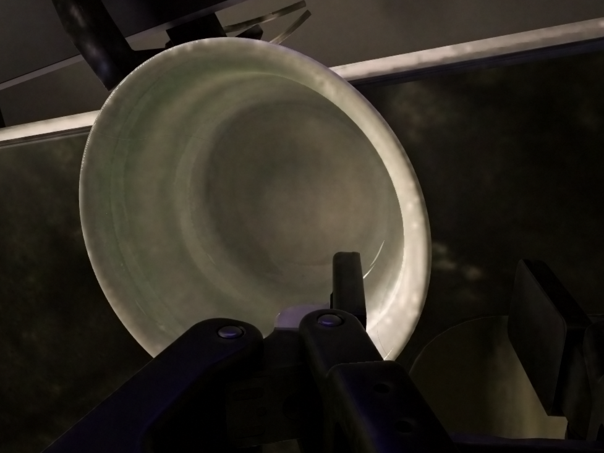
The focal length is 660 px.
[request] Which of the two, the spot at pixel column 153, row 245 or the spot at pixel column 207, row 63, is further from the camera? Answer in a sentence.
[reply] Depth comparison of the spot at pixel column 153, row 245 and the spot at pixel column 207, row 63: the farther is the spot at pixel column 153, row 245.
[request] Which sits further from the lens, the spot at pixel column 169, row 170 or the spot at pixel column 414, row 274? Answer in a sentence.
[reply] Between the spot at pixel column 414, row 274 and the spot at pixel column 169, row 170, the one lying at greater depth is the spot at pixel column 169, row 170.
[request] Tell me whether the spot at pixel column 544, row 199 is closer to the camera than the spot at pixel column 420, row 431. Write 1 for yes and 0 for no.
[reply] 0
[request] depth of the spot at pixel column 310, row 257
Answer in a sentence.
[reply] The distance between the lens and the spot at pixel column 310, row 257 is 24.2 cm.
[request] How far from the spot at pixel column 169, row 170 is the spot at pixel column 414, row 274? Answer in a sentence.
[reply] Measured point to point, the spot at pixel column 414, row 274 and the spot at pixel column 169, row 170 are 10.5 cm apart.
[request] what's the real distance the spot at pixel column 420, row 431 to the spot at pixel column 544, row 199
Answer in a sentence.
[reply] The spot at pixel column 420, row 431 and the spot at pixel column 544, row 199 sit about 14.5 cm from each other.
[request] Between the spot at pixel column 310, row 257 and the spot at pixel column 207, row 63, what's the distance? Answer in a sentence.
[reply] Going straight from the spot at pixel column 310, row 257 to the spot at pixel column 207, row 63 covers 8.4 cm.
